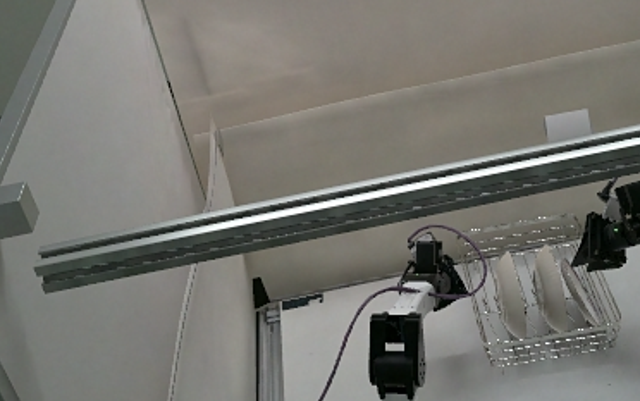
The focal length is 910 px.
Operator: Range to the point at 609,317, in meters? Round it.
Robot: 2.1 m.
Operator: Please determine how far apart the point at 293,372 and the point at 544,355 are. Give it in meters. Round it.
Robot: 0.6 m.
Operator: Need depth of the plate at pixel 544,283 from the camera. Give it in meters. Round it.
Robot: 2.0 m.
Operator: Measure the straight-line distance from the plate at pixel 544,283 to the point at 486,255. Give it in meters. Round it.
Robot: 0.4 m.
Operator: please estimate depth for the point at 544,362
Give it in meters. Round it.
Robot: 2.1 m.
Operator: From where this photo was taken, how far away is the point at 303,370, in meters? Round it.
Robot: 2.2 m.
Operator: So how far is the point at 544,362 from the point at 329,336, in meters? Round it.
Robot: 0.5 m.
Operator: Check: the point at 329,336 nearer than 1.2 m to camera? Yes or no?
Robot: No.
